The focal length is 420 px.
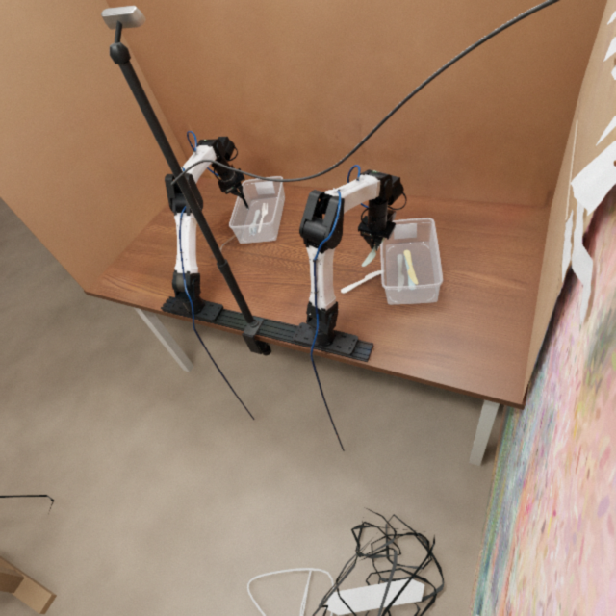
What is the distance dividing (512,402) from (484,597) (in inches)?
19.43

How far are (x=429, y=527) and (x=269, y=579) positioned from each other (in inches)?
25.28

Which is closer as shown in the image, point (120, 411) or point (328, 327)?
point (328, 327)

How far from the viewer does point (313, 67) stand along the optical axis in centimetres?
147.1

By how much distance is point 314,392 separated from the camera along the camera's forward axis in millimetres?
2098

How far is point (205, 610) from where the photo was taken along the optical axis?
5.249 ft

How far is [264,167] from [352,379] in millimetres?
1086

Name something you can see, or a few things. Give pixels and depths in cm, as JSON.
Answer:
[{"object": "black cable", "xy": [471, 48], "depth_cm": 56.7}]

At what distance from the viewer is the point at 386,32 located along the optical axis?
4.254 ft

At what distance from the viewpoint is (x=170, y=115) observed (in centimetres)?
188.6

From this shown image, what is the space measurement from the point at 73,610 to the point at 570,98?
99.40 inches

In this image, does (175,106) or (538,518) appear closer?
(538,518)

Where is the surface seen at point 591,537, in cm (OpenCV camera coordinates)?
(25.5, 20.7, 38.3)

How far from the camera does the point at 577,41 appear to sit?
1136mm

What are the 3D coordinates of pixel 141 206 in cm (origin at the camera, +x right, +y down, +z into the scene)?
(-74.6, -45.6, 190.9)

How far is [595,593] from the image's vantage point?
0.345 metres

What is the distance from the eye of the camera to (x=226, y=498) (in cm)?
185.2

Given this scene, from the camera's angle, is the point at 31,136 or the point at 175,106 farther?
the point at 175,106
